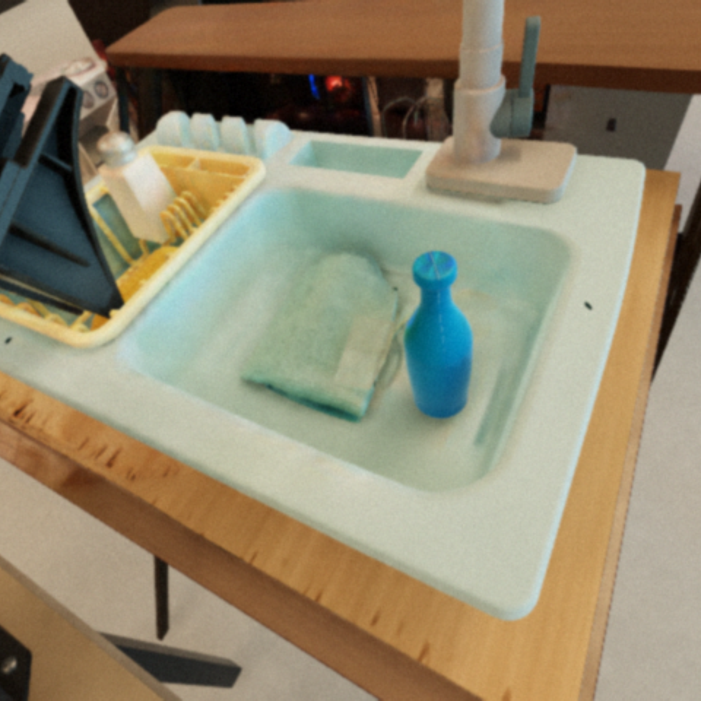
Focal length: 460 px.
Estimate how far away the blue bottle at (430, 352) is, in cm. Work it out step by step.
Physical size ≈ 3.2 cm
Endpoints: (404, 352), (473, 352)
Size in the image = 473 - 404 = 69 px
Depth = focal length * physical size / size in the image = 460 * 3.2 / 69 = 21.3 cm
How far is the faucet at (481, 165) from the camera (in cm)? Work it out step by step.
Physical size ≈ 8.1 cm
Endpoints: (432, 160), (570, 175)
Size in the image = sqrt((570 - 432)^2 + (175 - 160)^2) = 139 px
Depth = focal length * physical size / size in the image = 460 * 8.1 / 139 = 26.8 cm
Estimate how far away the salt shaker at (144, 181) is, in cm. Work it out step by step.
Physical size ≈ 4.1 cm
Endpoints: (114, 199), (161, 172)
Size in the image = sqrt((161 - 114)^2 + (199 - 172)^2) = 54 px
Depth = focal length * physical size / size in the image = 460 * 4.1 / 54 = 34.9 cm
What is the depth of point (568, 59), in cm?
33.0
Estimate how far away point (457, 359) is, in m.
0.21
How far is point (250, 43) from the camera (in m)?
0.47
